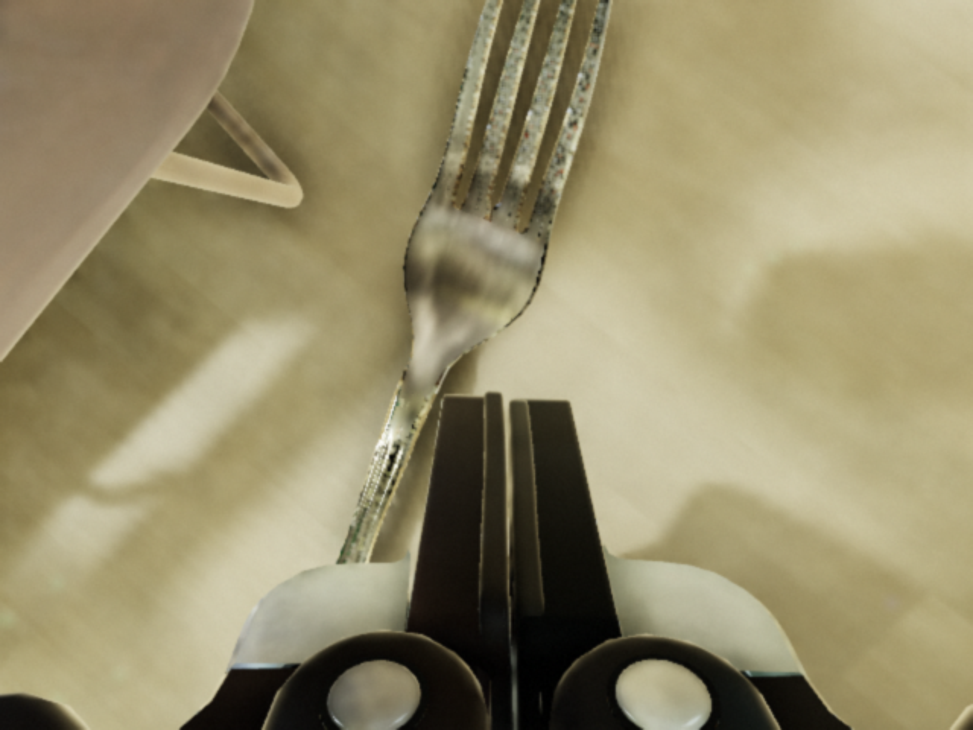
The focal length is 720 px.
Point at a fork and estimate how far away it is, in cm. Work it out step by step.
Position in the image: (458, 250)
Edge pixels: (402, 262), (533, 298)
Apparent size = √((533 - 402)² + (298 - 262)²) = 136 px
Physical size ≈ 2.7 cm
Depth = focal length × physical size / apparent size = 720 × 2.7 / 136 = 14.3 cm
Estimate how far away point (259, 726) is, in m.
0.043
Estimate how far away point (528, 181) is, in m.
0.132
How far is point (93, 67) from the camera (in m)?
0.070
